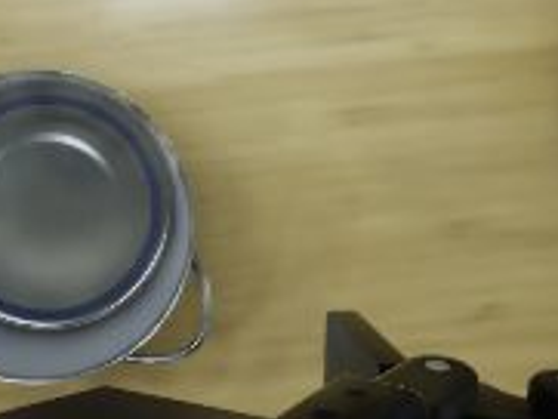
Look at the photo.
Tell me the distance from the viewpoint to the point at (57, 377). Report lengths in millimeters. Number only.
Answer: 282
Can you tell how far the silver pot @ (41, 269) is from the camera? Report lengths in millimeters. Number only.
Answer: 328
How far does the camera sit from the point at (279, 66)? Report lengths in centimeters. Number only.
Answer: 34.0
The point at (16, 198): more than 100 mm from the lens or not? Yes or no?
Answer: yes
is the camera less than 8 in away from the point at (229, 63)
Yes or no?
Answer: no
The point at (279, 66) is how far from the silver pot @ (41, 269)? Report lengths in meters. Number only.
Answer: 0.136
